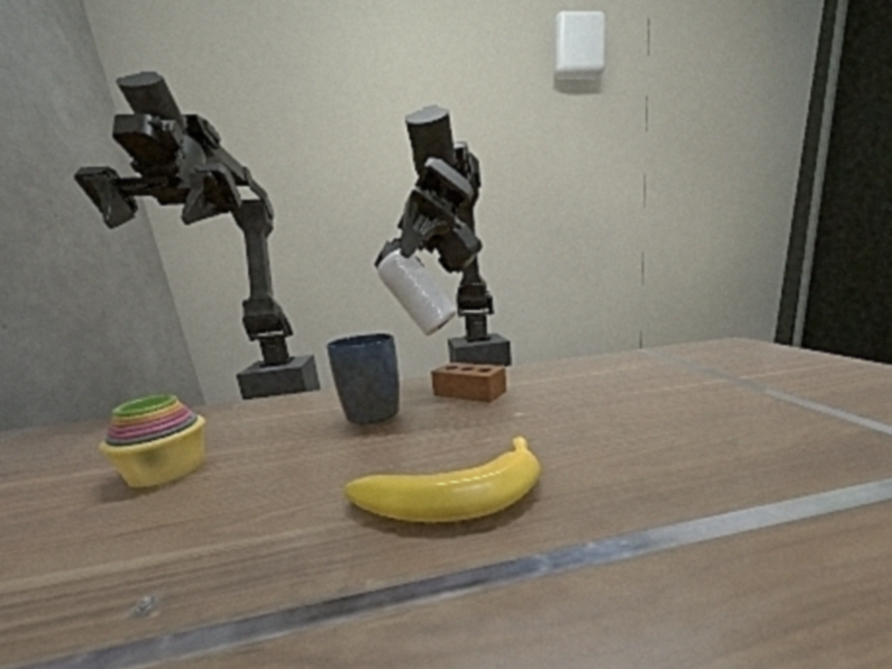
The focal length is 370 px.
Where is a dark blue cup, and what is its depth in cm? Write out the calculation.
Position in the image: (353, 359)
Opposite edges: (335, 384), (399, 374)
Size in the image = √((399 − 335)² + (384 − 374)²) = 65 px
Real size ≈ 7.7 cm
Distance = focal length × real size / size in the image = 370 × 7.7 / 65 = 43.8 cm
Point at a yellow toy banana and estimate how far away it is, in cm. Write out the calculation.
Position in the image: (404, 491)
Opposite edges: (370, 510), (540, 465)
Size in the image = √((540 − 370)² + (510 − 465)²) = 176 px
Real size ≈ 13.7 cm
Distance = focal length × real size / size in the image = 370 × 13.7 / 176 = 28.8 cm
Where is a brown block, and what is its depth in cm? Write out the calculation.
Position in the image: (468, 386)
Opposite edges: (432, 380), (505, 384)
Size in the image = √((505 − 432)² + (384 − 380)²) = 73 px
Real size ≈ 10.8 cm
Distance = focal length × real size / size in the image = 370 × 10.8 / 73 = 54.7 cm
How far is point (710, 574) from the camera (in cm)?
21.2
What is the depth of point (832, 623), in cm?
18.0
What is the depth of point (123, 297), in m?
1.11
